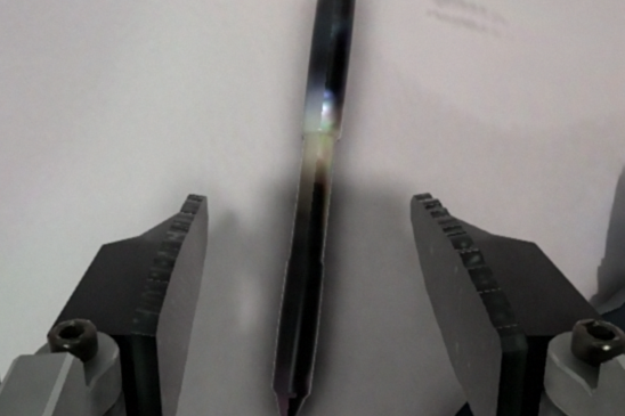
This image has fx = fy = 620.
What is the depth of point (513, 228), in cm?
18.4
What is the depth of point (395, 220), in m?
0.19
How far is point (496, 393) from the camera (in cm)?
7.9
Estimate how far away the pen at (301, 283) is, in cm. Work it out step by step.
True span ≈ 1.1 cm
Opposite edges: (284, 281), (322, 286)
Span in the image = √((322 - 284)² + (286 - 281)²) = 38 px
Distance from the camera = focal length · true span / span in the image = 620 · 1.1 / 38 = 17.9 cm
